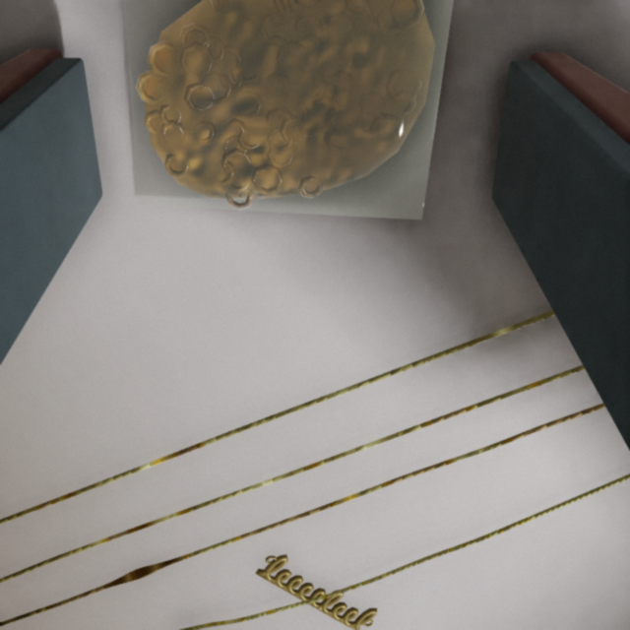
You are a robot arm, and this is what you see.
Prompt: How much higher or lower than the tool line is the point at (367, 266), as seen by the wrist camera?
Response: 2.6 centimeters down.

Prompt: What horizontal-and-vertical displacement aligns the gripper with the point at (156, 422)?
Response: 2.7 centimeters to the left / 5.8 centimeters down.

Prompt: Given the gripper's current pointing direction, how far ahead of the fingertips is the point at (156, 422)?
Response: ~0.5 centimeters.

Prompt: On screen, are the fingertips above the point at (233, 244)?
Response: Yes.

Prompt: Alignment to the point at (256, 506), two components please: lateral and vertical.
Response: 0.9 centimeters to the left / 8.0 centimeters down.

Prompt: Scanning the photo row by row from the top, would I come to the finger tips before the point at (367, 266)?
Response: Yes.

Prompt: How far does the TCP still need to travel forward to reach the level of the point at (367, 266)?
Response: ~0.5 centimeters.

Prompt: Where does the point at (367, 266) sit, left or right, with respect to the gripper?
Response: Right.

